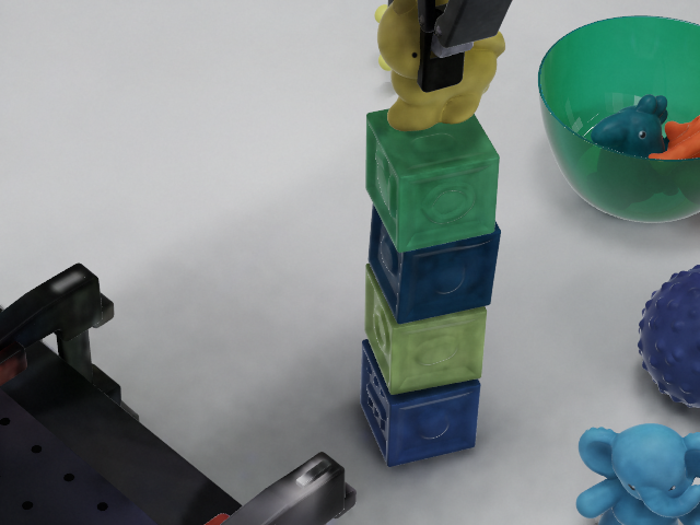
Along the camera's viewing axis, the dark blue block near (401, 280) is 1.04 meters out.
Along the camera's viewing axis, pixel (313, 149) is 1.33 meters out.
Along the camera's viewing axis, pixel (175, 3) is 1.45 meters out.
Along the camera's viewing axis, pixel (172, 304) is 1.22 meters out.
Along the camera's viewing axis, pixel (256, 1) is 1.46 meters out.
Along the camera's viewing axis, pixel (66, 244) is 1.26 meters out.
The scene depth at pixel (154, 299) is 1.22 meters.
